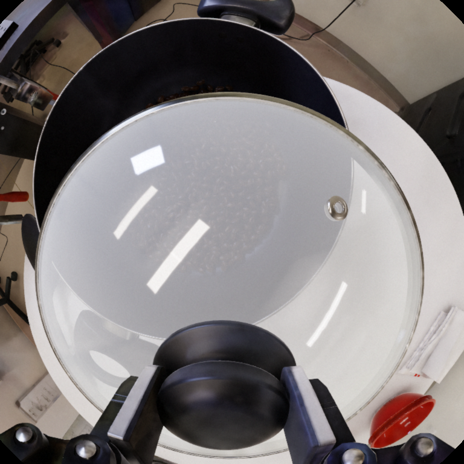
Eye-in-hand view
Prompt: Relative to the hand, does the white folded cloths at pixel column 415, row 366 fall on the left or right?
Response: right

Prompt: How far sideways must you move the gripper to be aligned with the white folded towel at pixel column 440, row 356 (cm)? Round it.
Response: 39 cm to the right

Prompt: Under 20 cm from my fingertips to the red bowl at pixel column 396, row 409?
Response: no

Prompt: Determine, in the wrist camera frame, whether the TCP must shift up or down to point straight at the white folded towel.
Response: down

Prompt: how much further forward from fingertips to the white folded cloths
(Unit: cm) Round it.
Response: about 15 cm

